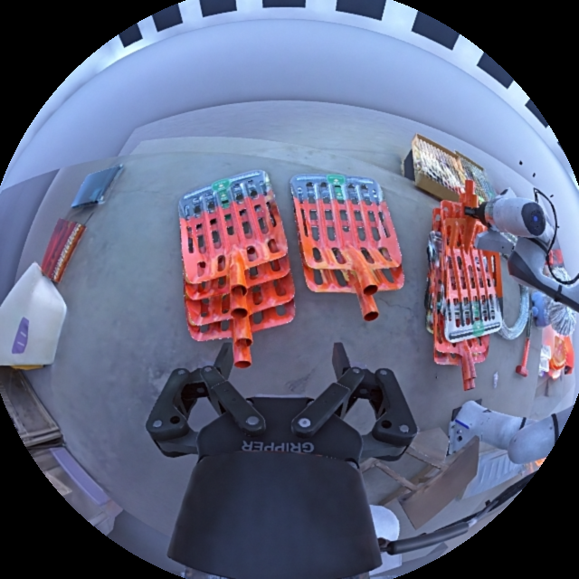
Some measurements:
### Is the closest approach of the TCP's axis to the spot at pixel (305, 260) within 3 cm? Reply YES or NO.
NO

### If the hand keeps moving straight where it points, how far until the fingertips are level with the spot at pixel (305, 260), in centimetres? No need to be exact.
Roughly 40 cm

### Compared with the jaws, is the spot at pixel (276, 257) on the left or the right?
Left

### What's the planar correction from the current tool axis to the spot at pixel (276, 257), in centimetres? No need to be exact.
Left by 3 cm, up by 3 cm

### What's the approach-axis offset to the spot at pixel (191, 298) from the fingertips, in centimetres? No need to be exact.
Roughly 32 cm

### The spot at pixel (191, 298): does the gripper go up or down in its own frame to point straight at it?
Down

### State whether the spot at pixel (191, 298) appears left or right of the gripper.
Left

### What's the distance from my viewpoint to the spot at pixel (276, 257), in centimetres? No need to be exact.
Roughly 53 cm

